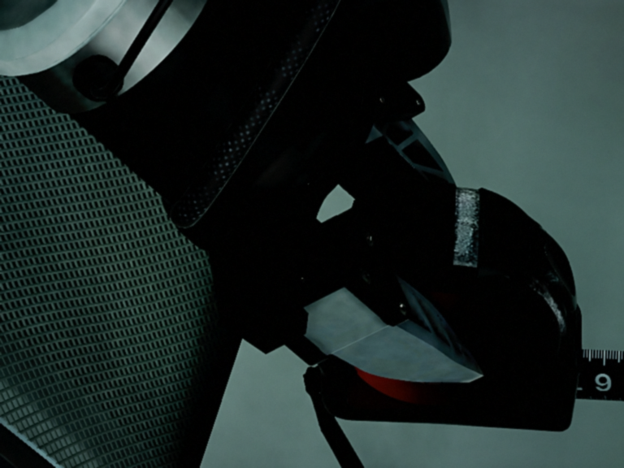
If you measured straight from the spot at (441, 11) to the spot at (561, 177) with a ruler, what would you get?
The direct distance between the spot at (441, 11) and the spot at (561, 177) works out to 37 cm.
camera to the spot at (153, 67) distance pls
The spot at (153, 67) has a depth from the camera of 64 cm.
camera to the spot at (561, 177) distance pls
In camera coordinates, the spot at (561, 177) has a depth of 101 cm.
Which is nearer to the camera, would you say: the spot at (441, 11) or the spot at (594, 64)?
Between the spot at (441, 11) and the spot at (594, 64), the one that comes first in depth is the spot at (441, 11).
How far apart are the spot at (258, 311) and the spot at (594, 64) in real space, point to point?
The spot at (258, 311) and the spot at (594, 64) sit about 44 cm from each other.
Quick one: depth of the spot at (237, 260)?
The scene depth at the spot at (237, 260) is 69 cm.
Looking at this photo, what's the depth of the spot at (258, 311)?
From the lens, the spot at (258, 311) is about 66 cm away.
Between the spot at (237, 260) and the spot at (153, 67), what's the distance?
A string stretched from the spot at (237, 260) to the spot at (153, 67) would measure 7 cm.
